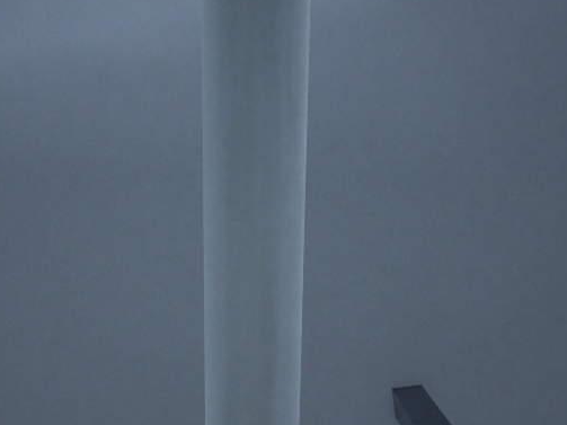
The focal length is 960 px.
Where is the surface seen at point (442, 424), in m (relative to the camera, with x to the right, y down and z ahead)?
(0.193, 0.257, 1.167)

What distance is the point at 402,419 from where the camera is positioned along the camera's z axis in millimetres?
1281

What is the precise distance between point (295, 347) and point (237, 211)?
0.035 ft

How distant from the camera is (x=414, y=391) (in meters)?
1.33

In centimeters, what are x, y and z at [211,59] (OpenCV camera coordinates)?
(-0.4, -0.9, 5.5)

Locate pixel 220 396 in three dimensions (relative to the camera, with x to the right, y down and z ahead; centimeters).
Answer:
(-0.4, 1.1, 6.0)

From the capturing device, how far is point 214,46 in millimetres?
54

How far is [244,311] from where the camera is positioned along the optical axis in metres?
0.06

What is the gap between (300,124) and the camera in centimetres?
5.6

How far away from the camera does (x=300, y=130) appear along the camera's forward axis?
5.6 cm

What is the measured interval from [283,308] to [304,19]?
0.02 metres

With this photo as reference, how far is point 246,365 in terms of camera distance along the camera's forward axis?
0.06 meters

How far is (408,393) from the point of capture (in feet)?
4.33

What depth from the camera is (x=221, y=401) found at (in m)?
0.06
